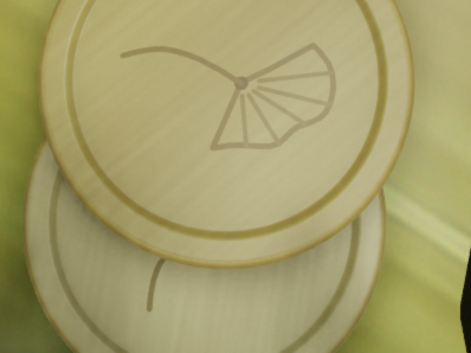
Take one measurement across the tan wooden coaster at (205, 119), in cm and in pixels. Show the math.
Actual span: about 7.7 cm
Edge pixels: (37, 82), (415, 82)
Span in pixels = 415 - 37 = 378 px
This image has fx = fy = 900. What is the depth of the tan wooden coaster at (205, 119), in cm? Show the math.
Depth = focal length * actual span / span in pixels = 900 * 7.7 / 378 = 18.3 cm
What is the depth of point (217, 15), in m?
0.187
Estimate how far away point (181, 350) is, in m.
0.189
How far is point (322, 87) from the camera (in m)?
0.183
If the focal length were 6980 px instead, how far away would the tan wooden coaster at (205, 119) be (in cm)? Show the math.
Depth = focal length * actual span / span in pixels = 6980 * 7.7 / 378 = 142.2 cm
